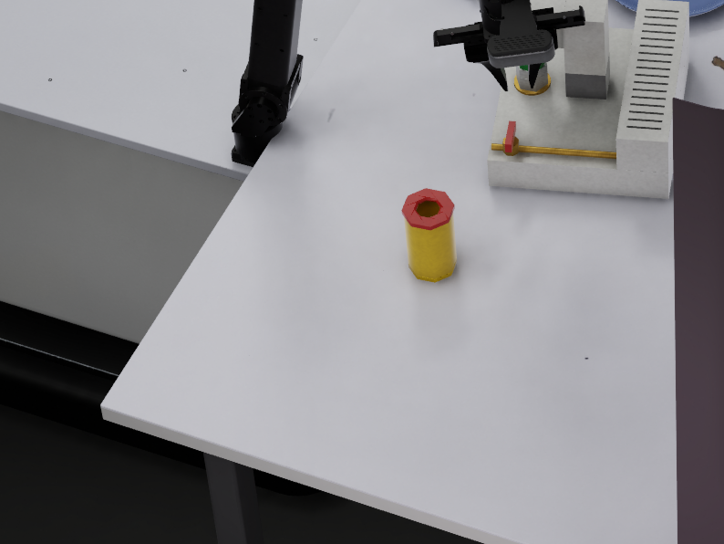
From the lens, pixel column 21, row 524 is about 5.08 meters away.
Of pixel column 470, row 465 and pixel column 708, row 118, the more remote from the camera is pixel column 470, row 465.
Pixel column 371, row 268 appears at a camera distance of 4.26 meters.
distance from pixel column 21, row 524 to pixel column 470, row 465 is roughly 1.19 meters
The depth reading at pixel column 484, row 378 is 4.14 meters.
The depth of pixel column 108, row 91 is 4.55 meters.
